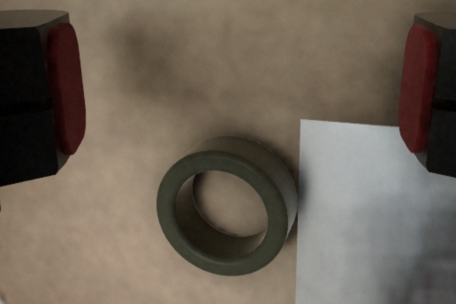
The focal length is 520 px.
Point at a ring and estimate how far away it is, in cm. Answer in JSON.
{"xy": [219, 155], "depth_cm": 19.2}
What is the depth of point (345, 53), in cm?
19.0
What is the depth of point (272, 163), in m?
0.202
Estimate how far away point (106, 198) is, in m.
0.240
